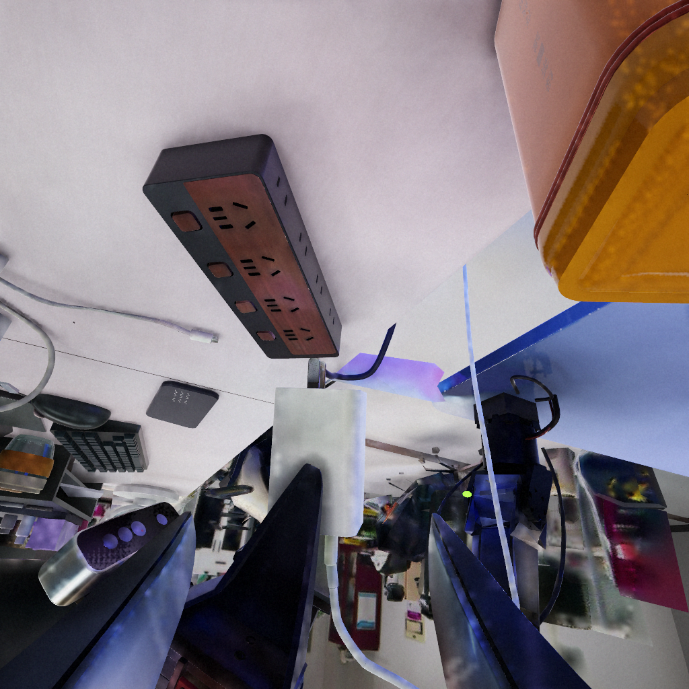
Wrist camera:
the power strip at x=223, y=186 lateral offset from the jaws: 5.6 centimeters left
pixel x=386, y=45 left or right of hand: right
forward gap from the gripper tips along the gripper's axis to pixel x=504, y=346: 30.8 centimeters
